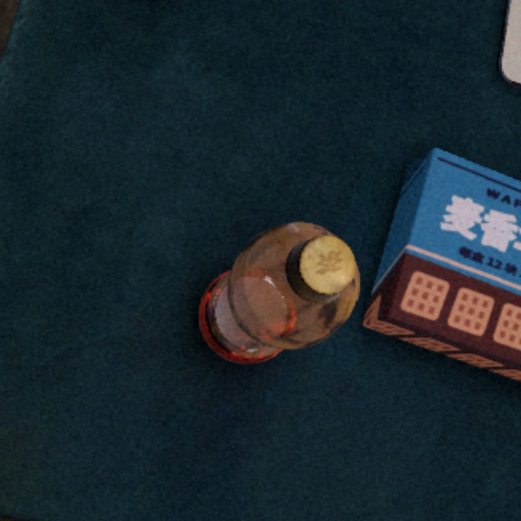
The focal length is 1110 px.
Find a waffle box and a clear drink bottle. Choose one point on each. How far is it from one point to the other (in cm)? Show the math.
Waffle box: at (489, 281), depth ≈ 80.7 cm
Clear drink bottle: at (250, 306), depth ≈ 62.8 cm
Offset in the image plane ≈ 15.0 cm
Depth offset = 80.7 − 62.8 = 17.9 cm
Total distance = √(offset in the image plane² + depth offset²) = √(15.0² + 17.9²) = 23.4 cm
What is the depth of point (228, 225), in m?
0.79
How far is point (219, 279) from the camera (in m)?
0.75
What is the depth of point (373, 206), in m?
0.83
